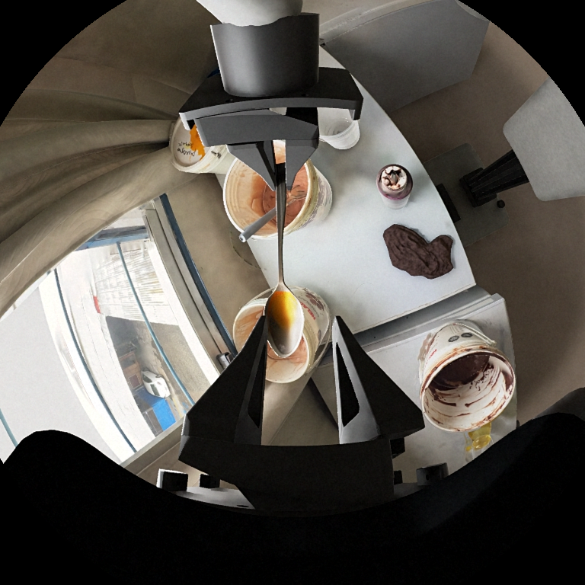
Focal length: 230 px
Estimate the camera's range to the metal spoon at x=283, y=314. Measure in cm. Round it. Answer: ~21 centimeters
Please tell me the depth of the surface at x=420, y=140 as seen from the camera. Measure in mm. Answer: ~997 millimeters
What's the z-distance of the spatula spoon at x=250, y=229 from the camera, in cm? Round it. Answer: ~42 centimeters
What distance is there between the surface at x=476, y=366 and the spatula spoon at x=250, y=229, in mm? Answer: ~594 millimeters
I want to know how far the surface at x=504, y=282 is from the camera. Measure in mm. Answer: ~977 millimeters
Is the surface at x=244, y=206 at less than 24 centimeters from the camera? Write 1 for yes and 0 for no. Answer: 0
